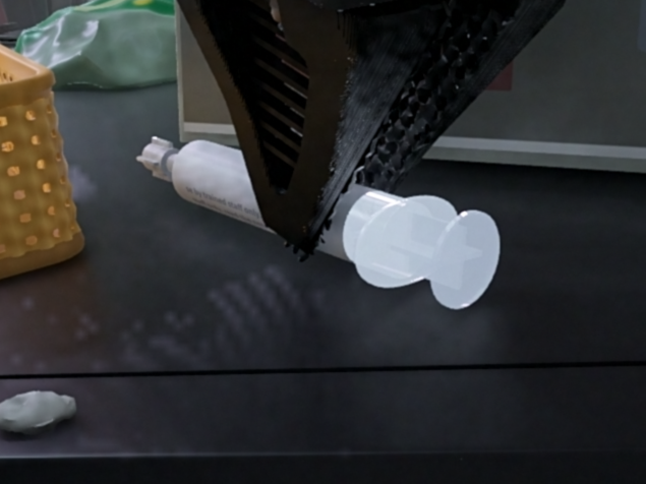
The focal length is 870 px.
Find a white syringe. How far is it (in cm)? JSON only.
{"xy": [454, 259], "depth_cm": 18.1}
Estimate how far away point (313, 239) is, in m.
0.207
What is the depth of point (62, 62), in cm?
42.1
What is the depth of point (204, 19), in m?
0.181
